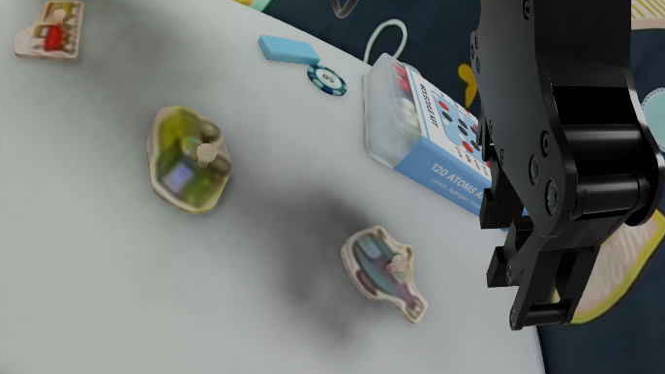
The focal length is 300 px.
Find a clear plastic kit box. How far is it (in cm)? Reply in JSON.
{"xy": [376, 136], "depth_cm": 22.2}
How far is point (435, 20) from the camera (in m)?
0.315
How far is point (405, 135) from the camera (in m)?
0.205
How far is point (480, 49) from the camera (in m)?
0.087
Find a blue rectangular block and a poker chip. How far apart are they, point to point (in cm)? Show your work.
Blue rectangular block: at (277, 46), depth: about 24.9 cm
Poker chip: at (328, 82), depth: about 26.1 cm
Gap across the image: about 5.4 cm
Depth gap = 26.1 - 24.9 = 1.2 cm
Straight-line distance = sqrt(gap across the image^2 + depth gap^2) = sqrt(5.4^2 + 1.2^2) = 5.5 cm
